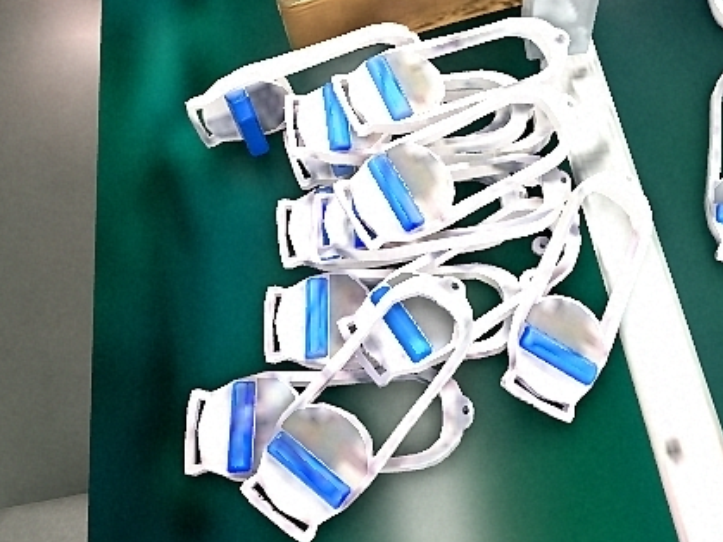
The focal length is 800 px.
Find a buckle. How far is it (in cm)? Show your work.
Position in the image: (328, 470)
Edges: (324, 366), (407, 434)
Apparent size = √((407 - 324)² + (434 - 366)²) = 107 px
Physical size ≈ 5.6 cm
Distance from the camera = focal length × physical size / apparent size = 800 × 5.6 / 107 = 41.9 cm
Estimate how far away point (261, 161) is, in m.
0.519
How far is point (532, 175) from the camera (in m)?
0.467
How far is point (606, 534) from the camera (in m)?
0.415
